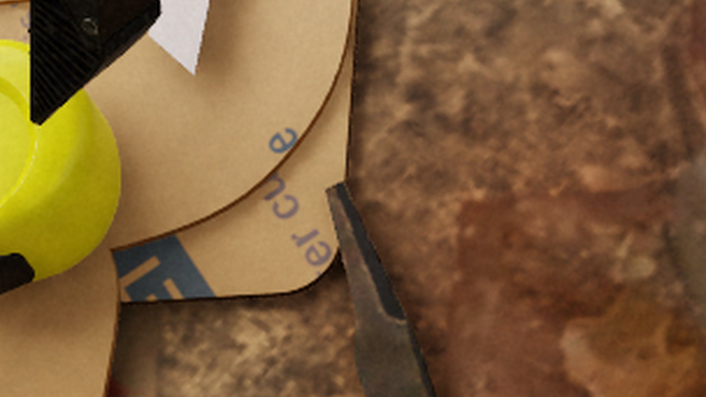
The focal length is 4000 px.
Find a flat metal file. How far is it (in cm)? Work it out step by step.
Location: (382, 316)
Opposite edges: (355, 353), (415, 334)
Size in pixels = √((415 − 355)² + (353 − 334)²) = 63 px
True size ≈ 1.9 cm
Distance from the camera = focal length × true size ÷ size in pixels = 4000 × 1.9 ÷ 63 = 120.6 cm
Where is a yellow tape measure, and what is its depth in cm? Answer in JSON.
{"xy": [38, 210], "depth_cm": 120.5}
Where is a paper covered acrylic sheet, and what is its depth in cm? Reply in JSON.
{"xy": [282, 221], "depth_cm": 122.1}
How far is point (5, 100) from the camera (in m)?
1.230
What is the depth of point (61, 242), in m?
1.218
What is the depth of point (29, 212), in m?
1.205
